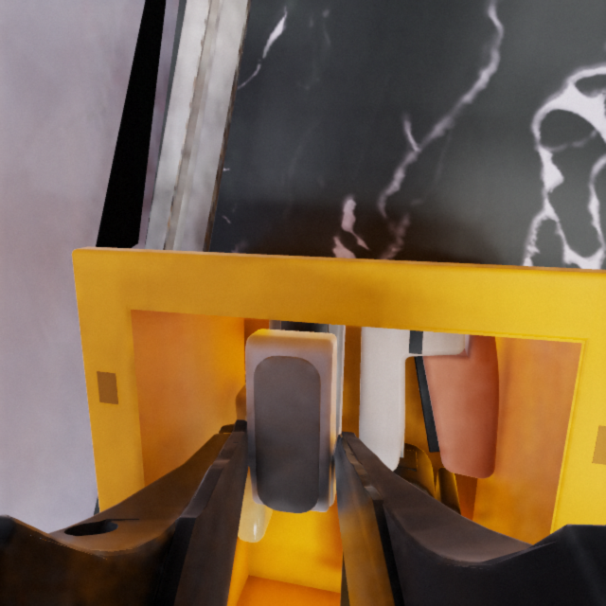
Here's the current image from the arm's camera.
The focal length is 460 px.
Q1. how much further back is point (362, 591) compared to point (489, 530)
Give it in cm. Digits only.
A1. 2.7

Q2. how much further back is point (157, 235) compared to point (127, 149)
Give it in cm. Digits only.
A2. 3.2

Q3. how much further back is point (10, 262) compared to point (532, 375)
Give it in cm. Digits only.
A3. 5.0

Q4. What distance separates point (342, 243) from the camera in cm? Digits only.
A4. 16.7

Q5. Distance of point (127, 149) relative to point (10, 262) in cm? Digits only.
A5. 6.3

